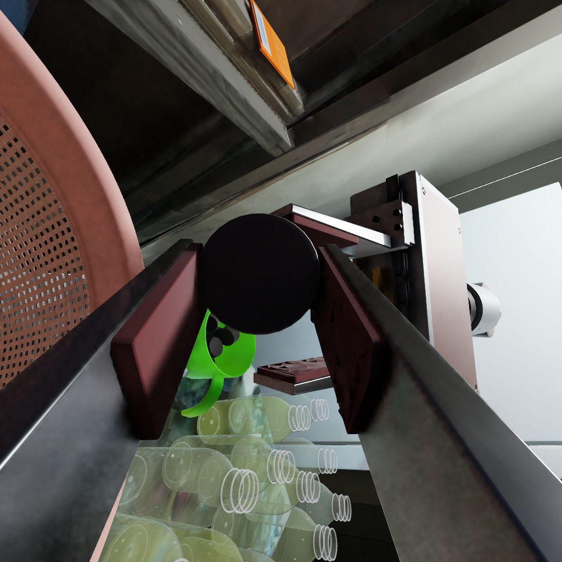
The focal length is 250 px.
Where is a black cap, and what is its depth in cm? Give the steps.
Location: (251, 270)
Opposite edges: (197, 274), (320, 274)
Apparent size = 320 - 197 = 123 px
Physical size ≈ 3.1 cm
Depth = focal length * physical size / apparent size = 250 * 3.1 / 123 = 6.3 cm
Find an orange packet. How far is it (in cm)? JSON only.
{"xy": [274, 54], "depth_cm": 28.8}
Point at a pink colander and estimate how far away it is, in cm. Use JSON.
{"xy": [36, 123], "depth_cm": 14.3}
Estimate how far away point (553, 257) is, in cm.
47.7
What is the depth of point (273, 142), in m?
0.377
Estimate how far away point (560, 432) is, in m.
0.484
